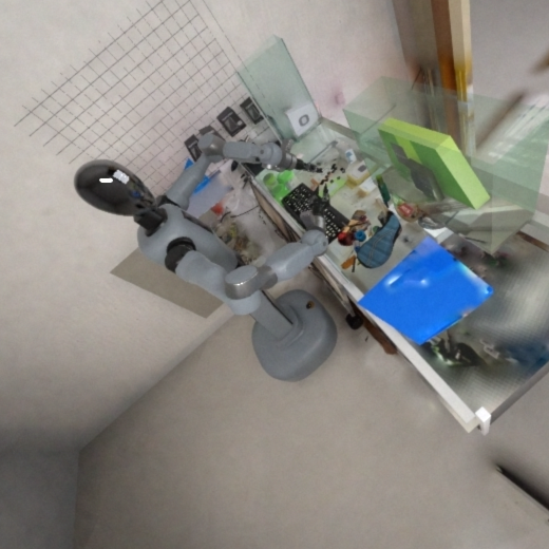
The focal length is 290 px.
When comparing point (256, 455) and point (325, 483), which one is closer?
point (325, 483)

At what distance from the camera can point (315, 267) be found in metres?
1.48

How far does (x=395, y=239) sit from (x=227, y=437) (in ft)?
6.11

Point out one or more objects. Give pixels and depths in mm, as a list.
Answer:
- blue folder [403, 296]: 892 mm
- transparent glass panel [269, 93]: 1489 mm

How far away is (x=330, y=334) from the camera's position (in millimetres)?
1835

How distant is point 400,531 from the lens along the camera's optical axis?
1.37 metres

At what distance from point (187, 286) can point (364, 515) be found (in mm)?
1765

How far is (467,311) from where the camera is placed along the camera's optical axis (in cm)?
76.2

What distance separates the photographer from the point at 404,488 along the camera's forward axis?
4.673 ft

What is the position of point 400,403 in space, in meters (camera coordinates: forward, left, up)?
(1.590, -0.723, -0.727)

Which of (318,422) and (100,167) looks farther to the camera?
(318,422)

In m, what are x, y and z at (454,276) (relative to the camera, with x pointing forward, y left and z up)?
(0.824, -0.565, -0.003)

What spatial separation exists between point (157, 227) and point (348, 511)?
5.471 ft

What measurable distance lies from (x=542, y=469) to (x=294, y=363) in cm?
126.8

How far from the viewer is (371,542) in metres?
1.42

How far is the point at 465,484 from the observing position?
1291mm

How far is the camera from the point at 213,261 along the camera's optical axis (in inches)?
50.96

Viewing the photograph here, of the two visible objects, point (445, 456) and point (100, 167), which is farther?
point (445, 456)
